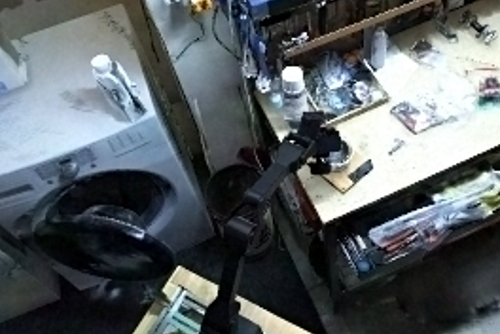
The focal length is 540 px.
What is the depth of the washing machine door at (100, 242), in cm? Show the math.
Actual size ≈ 49.8 cm
Edges: (35, 242), (166, 242)
Apparent size = 166 - 35 = 131 px
Depth = focal length × actual size / apparent size = 540 × 49.8 / 131 = 205.3 cm
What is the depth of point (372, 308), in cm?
236.4
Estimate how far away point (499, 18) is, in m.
2.048
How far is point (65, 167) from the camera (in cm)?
183.9
